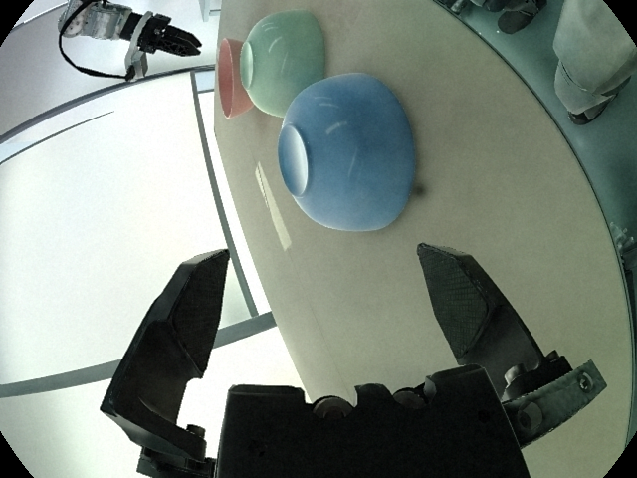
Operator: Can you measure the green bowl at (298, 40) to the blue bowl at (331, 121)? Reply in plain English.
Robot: Estimated: 115mm.
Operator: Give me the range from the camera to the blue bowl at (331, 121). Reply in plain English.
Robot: It's roughly 142mm from the lens.
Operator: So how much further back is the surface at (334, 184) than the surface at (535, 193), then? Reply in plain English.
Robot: My estimate is 68mm.
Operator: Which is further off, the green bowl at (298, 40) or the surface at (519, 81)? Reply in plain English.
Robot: The green bowl at (298, 40) is more distant.
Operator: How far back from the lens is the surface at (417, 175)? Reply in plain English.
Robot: Estimated at 154mm.
